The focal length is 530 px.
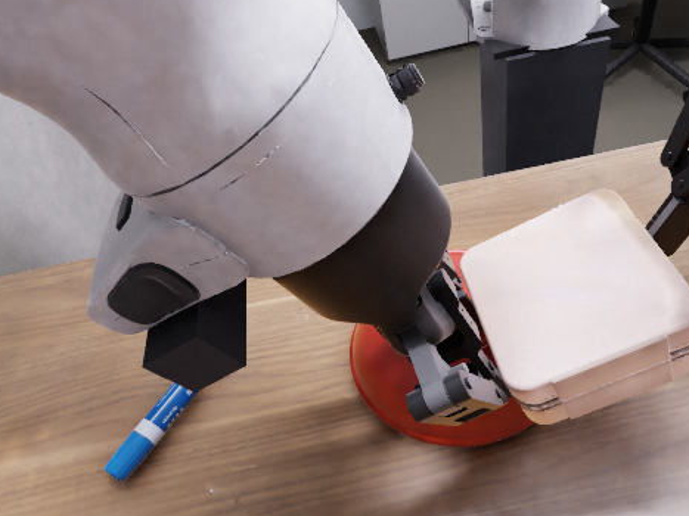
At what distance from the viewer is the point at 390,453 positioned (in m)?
0.349

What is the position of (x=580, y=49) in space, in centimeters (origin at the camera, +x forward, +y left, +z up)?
(67.3, -31.3, 27.7)

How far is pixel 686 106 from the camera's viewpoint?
27.0cm

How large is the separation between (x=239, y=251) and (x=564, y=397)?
0.179 m

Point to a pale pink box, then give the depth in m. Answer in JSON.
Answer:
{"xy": [564, 301], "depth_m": 0.256}

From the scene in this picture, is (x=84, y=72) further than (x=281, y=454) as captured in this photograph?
No

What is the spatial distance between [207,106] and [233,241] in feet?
0.144

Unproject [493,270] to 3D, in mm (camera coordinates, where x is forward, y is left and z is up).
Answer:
(290, -84, -7)

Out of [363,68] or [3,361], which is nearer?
[363,68]

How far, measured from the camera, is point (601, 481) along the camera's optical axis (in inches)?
12.06

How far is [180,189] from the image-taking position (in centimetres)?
14.3

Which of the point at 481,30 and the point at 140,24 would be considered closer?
the point at 140,24

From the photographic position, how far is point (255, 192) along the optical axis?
0.145 m

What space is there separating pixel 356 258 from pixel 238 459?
9.85 inches

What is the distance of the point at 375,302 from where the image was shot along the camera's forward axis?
0.640 ft

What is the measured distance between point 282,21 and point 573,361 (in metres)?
0.195

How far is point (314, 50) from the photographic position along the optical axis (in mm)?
137

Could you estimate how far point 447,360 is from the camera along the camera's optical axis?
246mm
